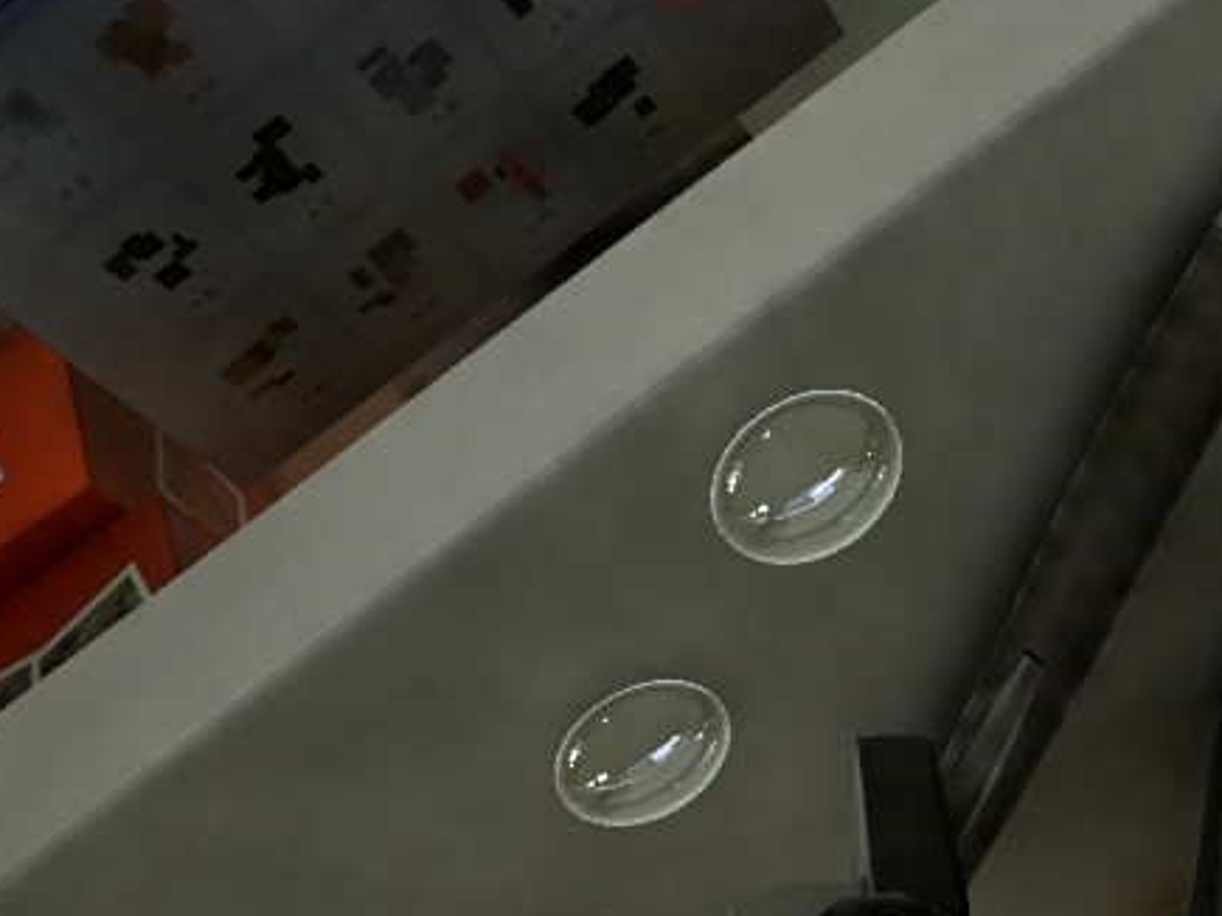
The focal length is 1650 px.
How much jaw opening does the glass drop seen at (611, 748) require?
About 1.9 centimetres.
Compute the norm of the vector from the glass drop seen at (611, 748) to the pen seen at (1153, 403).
About 6.5 centimetres.
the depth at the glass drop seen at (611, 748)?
About 16.6 centimetres.
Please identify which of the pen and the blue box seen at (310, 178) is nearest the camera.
The pen.
